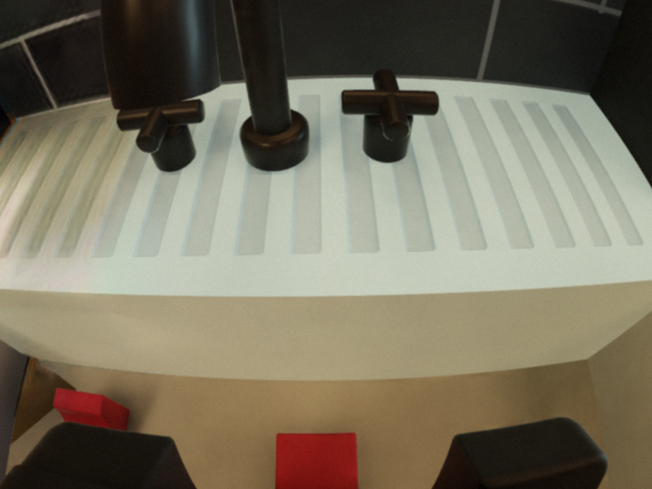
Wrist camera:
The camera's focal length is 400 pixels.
Which is the more faraway one, the point at x=334, y=482 or the point at x=73, y=399? point at x=73, y=399
What distance separates the point at x=389, y=145 from the camera? Use cm. Leave out the unit. 13.8
How far away does the point at x=523, y=487 sit from the point where this was shot? Use cm. Leave out the unit. 3.7
how much farther is the point at x=277, y=138 compared to the point at x=264, y=7
Use cm. Leave out the unit. 3.7
How far off is the point at x=294, y=137 from whoever took this picture? Use cm. Leave out the unit. 13.6
Compute the norm of the vector from the point at x=264, y=7 to the point at x=523, y=487. Use cm. Leave out the unit. 12.0
